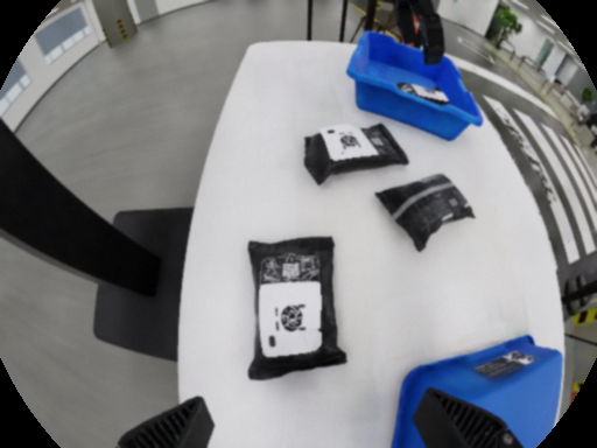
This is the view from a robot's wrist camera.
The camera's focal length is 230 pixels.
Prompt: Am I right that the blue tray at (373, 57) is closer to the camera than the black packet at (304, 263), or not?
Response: no

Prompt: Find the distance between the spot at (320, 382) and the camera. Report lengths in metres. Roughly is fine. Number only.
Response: 0.18

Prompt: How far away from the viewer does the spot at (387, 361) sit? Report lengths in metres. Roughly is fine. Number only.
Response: 0.19

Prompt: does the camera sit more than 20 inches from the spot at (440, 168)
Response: no

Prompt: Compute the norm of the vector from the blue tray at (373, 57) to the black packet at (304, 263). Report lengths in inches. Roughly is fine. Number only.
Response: 22

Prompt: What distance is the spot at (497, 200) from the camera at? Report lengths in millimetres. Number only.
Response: 275

